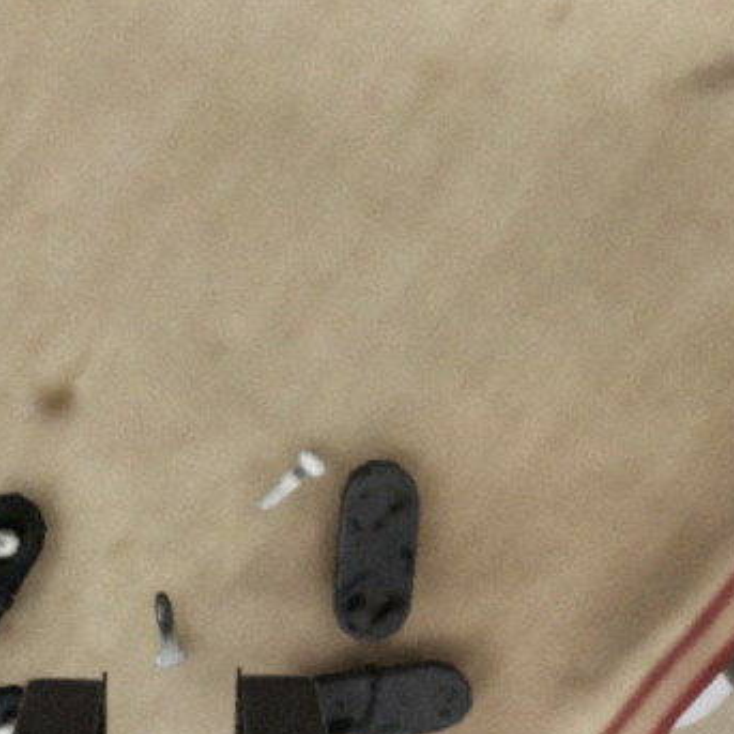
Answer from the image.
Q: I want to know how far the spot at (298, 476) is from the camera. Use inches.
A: 6.0
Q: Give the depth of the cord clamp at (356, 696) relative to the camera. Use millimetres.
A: 160
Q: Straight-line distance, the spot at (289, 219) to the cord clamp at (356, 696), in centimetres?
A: 6.1
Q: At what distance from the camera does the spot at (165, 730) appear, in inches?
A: 6.4
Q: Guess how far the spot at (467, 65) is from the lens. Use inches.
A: 5.6
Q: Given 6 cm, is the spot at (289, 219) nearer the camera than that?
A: No.
